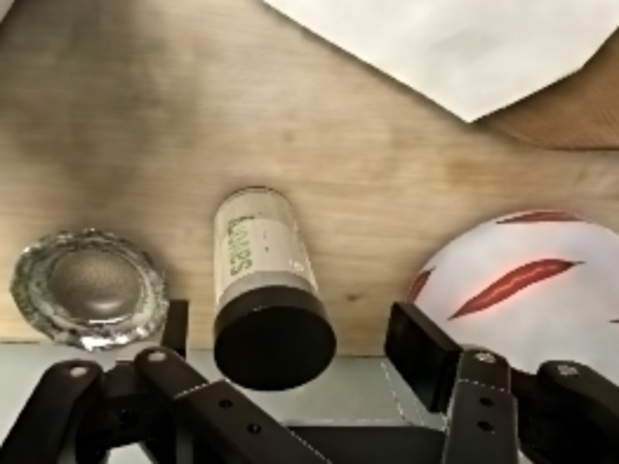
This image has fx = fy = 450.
Say how far the spice bottle at 274,239 is from the dish at 64,302.
15.0 cm.

Depth to the spice bottle at 274,239, please.
21.1 cm.

Checking: how far is the dish at 64,302 from my camera right now?
25.6 cm.

